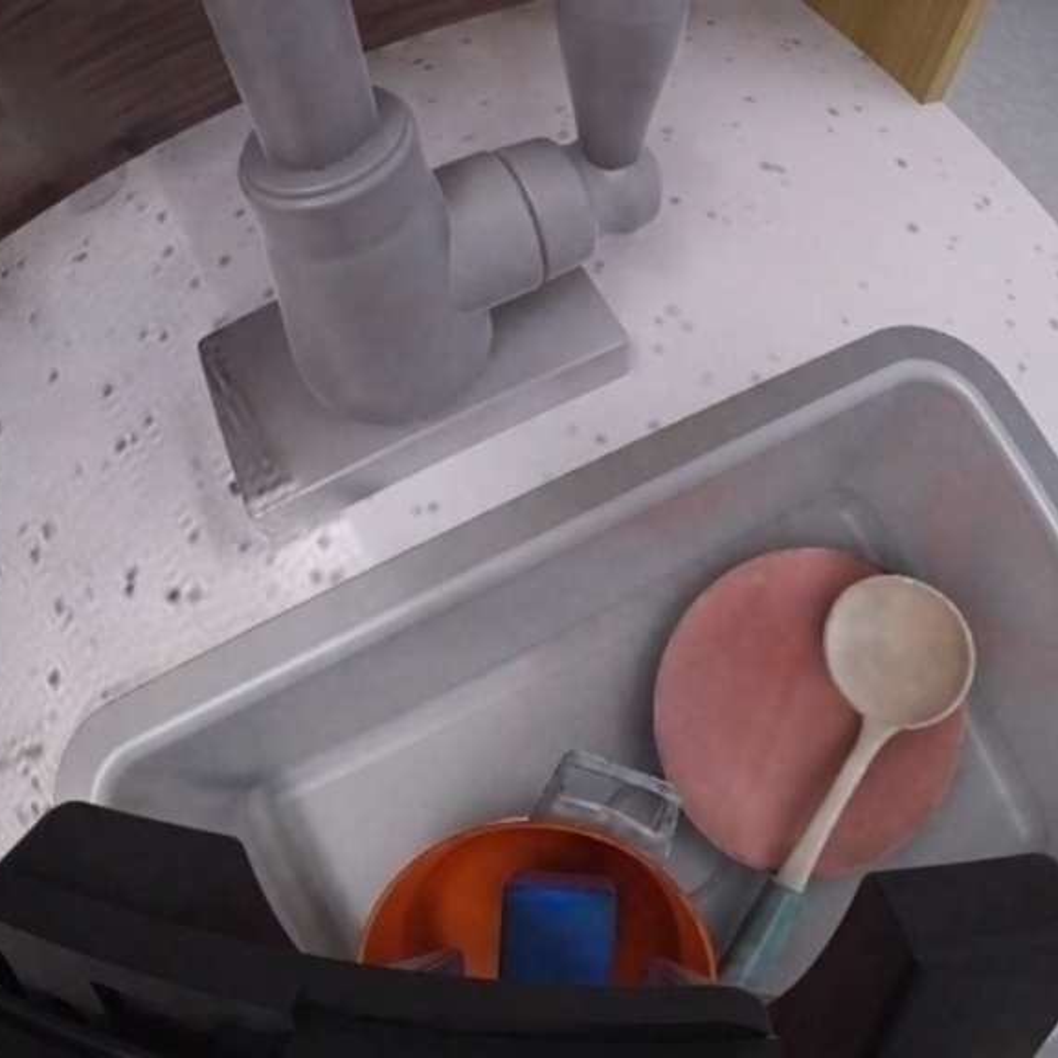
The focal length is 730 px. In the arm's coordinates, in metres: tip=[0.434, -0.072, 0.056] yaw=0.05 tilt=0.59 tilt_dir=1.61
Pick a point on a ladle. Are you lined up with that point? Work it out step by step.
Ladle: pixel (880, 660)
Where the gripper would land: (557, 948)
Error right in the picture: about 0.094 m
Error up in the picture: about 0.079 m
Picture right, in the arm's axes = (cos(yaw), sin(yaw)) = (cos(0.05), sin(0.05)) = (0.999, 0.050)
Picture up, in the arm's axes = (-sin(yaw), cos(yaw)) = (-0.050, 0.999)
Move = error right * picture right + error up * picture up = 0.094 * (0.999, 0.050) + 0.079 * (-0.050, 0.999) = (0.090, 0.084) m
Target = tip + move = (0.434, -0.072) + (0.090, 0.084) = (0.524, 0.012) m
Distance to move = sqrt(0.090^2 + 0.084^2) = 0.123 m
Lined up (within 0.02 m)? 0.123 >= 0.02, so no
